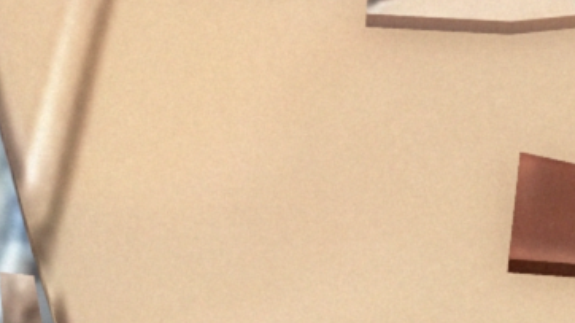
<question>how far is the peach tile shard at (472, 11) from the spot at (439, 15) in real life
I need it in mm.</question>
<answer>7 millimeters.</answer>
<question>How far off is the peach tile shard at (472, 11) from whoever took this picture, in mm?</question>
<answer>611 millimeters.</answer>
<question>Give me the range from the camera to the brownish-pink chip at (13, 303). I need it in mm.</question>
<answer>564 millimeters.</answer>
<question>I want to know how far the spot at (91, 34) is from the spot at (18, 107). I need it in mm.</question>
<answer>26 millimeters.</answer>
